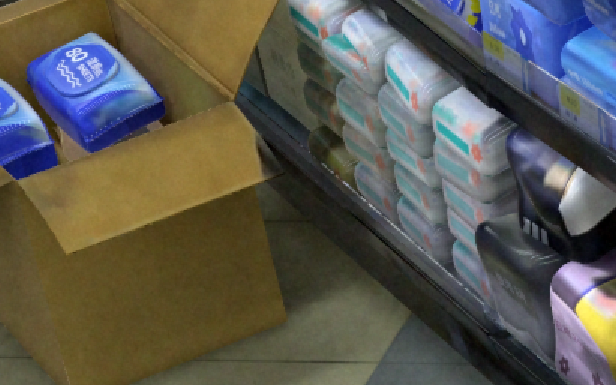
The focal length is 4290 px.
Relative to the camera, the cardboard box @ 92,277 sits at a depth of 4.57 m.
Comparing how far the point at 558,282 and the point at 38,102 are from the camera, the nearer is the point at 558,282.
The image puts the point at 432,84 at a depth of 4.34 m.
The point at 219,42 is at a depth of 4.62 m.
In this image, the depth of the point at 381,114 is roughly 4.44 m.
